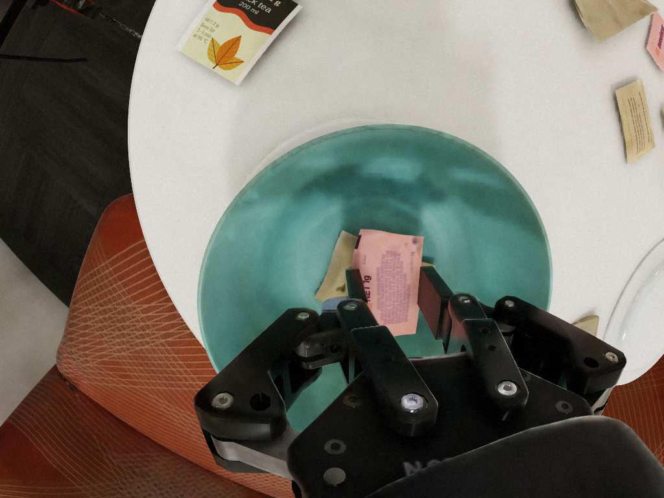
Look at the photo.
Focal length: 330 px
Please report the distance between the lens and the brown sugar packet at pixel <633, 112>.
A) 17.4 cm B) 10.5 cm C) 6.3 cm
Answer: A) 17.4 cm
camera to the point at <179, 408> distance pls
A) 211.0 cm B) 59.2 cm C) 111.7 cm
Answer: B) 59.2 cm
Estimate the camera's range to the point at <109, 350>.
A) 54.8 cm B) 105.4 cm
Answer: A) 54.8 cm
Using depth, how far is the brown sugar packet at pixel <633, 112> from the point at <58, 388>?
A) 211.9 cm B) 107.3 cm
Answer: B) 107.3 cm
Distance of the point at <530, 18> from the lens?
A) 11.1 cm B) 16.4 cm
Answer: B) 16.4 cm
